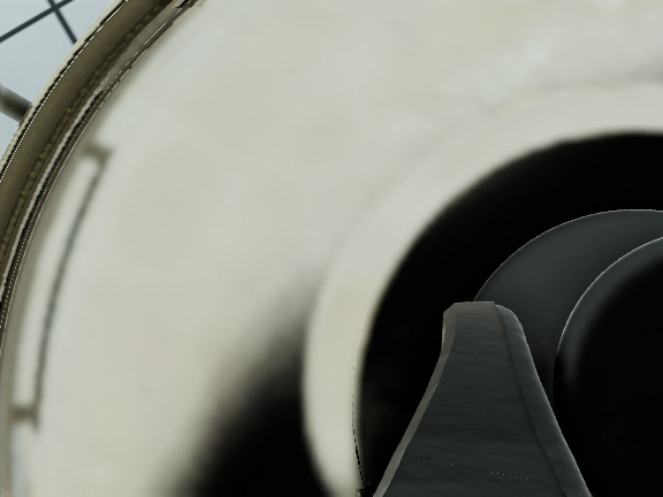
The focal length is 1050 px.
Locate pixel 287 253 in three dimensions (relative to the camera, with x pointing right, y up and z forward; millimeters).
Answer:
(-6, -1, 150)

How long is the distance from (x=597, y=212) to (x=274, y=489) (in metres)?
0.059

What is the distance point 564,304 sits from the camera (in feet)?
0.460

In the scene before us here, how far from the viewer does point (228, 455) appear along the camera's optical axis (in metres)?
0.145

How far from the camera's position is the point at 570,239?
144 mm

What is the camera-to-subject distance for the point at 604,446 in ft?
0.364

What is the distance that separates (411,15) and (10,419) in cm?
8.8

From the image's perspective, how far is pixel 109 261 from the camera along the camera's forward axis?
15.6 centimetres

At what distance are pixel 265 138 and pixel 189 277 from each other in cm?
2.3

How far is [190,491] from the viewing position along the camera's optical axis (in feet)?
0.476

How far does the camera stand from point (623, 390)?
0.368 feet

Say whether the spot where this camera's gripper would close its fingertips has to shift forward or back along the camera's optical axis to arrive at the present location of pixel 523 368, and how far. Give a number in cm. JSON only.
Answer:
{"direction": "back", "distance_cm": 2.3}

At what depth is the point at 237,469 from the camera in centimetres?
14.5

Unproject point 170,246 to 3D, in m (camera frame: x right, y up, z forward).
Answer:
(-0.024, 0.000, 0.153)

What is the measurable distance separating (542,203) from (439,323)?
0.074ft

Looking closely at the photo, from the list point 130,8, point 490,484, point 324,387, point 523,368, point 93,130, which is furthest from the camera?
point 130,8

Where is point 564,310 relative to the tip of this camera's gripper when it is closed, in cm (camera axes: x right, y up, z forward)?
(-1.1, 0.6, 1.2)

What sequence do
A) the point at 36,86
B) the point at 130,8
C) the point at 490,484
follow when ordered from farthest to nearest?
1. the point at 36,86
2. the point at 130,8
3. the point at 490,484

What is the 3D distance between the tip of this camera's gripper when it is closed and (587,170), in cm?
3.3

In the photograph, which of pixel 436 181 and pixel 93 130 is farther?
pixel 93 130

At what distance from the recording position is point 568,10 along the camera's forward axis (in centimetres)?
15.7

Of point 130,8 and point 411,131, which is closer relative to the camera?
point 411,131

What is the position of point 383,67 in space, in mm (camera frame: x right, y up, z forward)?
(8, 27, 156)

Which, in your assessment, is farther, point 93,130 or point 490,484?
point 93,130

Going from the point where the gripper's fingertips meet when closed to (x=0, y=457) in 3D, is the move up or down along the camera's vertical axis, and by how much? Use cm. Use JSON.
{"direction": "down", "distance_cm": 2.0}

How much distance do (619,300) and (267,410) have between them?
0.054m

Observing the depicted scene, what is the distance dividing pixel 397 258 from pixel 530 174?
0.073 ft
